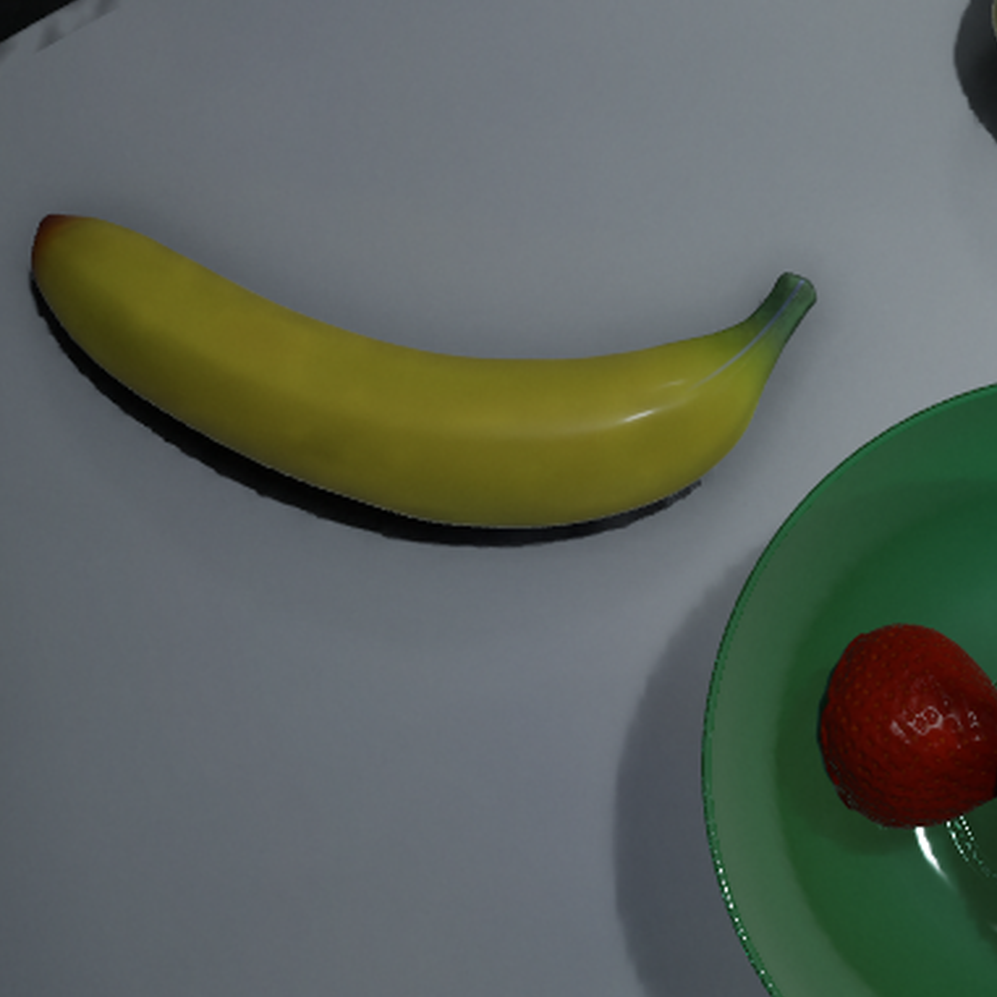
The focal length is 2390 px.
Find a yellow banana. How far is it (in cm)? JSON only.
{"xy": [689, 417], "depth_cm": 52.3}
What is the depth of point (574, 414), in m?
0.519
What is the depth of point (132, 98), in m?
0.578
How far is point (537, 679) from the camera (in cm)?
54.8
